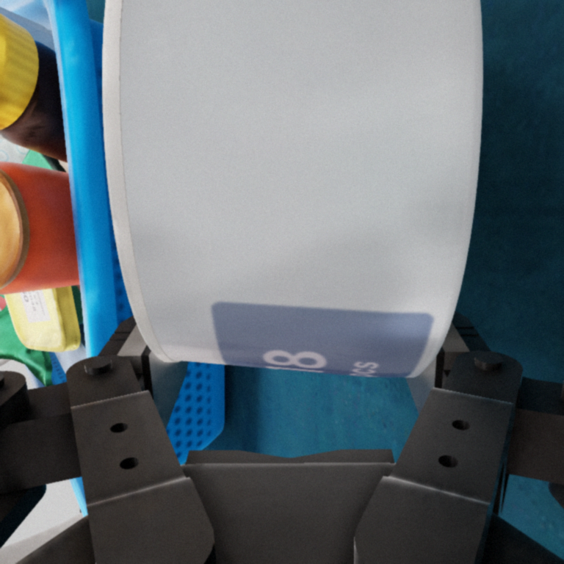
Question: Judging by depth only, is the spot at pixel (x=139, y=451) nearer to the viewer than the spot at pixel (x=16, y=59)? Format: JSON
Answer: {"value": true}

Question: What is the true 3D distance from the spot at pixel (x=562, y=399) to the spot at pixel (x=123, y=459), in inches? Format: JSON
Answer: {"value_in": 3.0}

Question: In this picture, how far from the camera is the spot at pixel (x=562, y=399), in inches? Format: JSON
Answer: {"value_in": 4.2}

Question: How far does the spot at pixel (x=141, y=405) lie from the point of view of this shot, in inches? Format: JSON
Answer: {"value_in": 3.6}

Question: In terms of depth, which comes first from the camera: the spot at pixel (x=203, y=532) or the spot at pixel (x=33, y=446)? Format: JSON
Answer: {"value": "spot at pixel (x=203, y=532)"}

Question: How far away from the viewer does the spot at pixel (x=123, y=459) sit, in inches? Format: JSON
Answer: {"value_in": 3.1}

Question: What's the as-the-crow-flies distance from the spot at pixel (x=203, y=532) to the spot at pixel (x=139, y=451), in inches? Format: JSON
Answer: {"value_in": 0.8}

